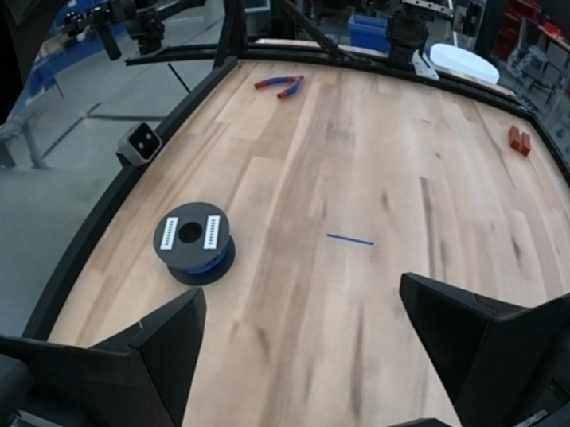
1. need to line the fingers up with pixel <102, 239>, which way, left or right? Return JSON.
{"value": "left"}
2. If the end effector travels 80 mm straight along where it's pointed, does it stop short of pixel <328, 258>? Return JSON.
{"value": true}
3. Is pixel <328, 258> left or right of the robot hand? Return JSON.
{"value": "right"}
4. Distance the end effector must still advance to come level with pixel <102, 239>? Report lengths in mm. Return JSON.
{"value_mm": 172}
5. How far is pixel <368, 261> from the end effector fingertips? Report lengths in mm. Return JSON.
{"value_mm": 169}
